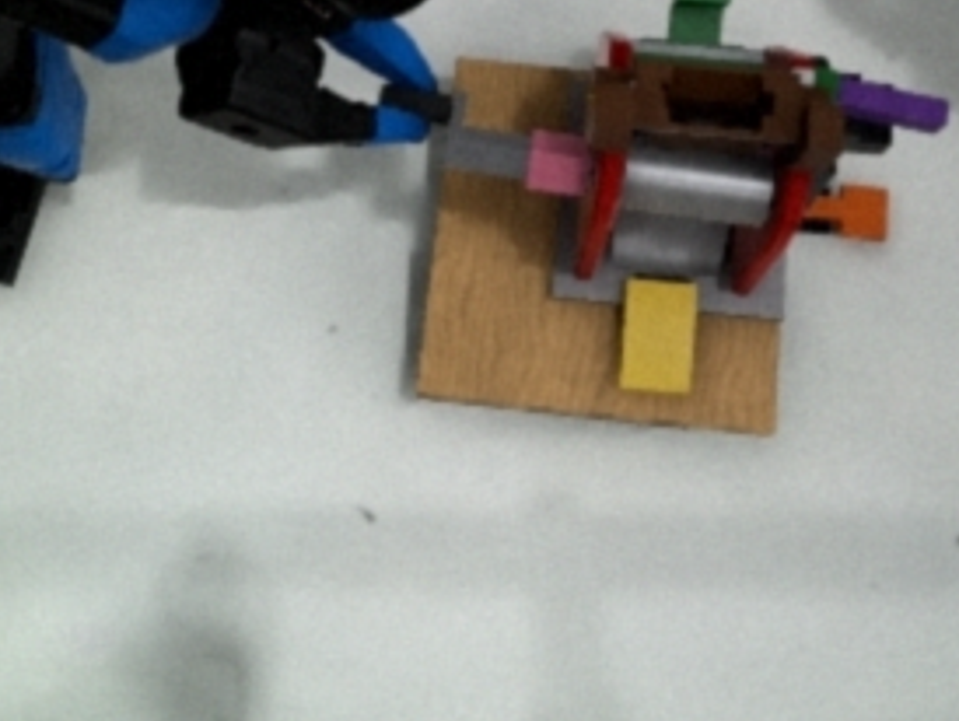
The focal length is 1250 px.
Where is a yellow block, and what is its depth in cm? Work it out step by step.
Position in the image: (656, 337)
Edge pixels: (653, 391), (661, 284)
Size in the image = sqrt((661 - 653)^2 + (391 - 284)^2) = 107 px
Real size: about 4.3 cm
Distance from the camera = focal length * real size / size in the image = 1250 * 4.3 / 107 = 50.2 cm
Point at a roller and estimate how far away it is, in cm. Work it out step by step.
Position in the image: (715, 176)
Edge pixels: (693, 216), (703, 150)
Size in the image = sqrt((703 - 693)^2 + (216 - 150)^2) = 67 px
Real size: about 2.4 cm
Distance from the camera = focal length * real size / size in the image = 1250 * 2.4 / 67 = 44.8 cm
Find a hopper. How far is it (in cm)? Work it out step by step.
Position in the image: (719, 96)
Edge pixels: (592, 102), (842, 125)
Size in the image = sqrt((842 - 592)^2 + (125 - 102)^2) = 251 px
Real size: about 8.2 cm
Distance from the camera = focal length * real size / size in the image = 1250 * 8.2 / 251 = 40.8 cm
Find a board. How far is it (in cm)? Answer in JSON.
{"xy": [575, 365], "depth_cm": 50.5}
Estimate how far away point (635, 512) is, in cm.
51.7
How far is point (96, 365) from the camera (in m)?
0.54
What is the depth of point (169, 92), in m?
0.57
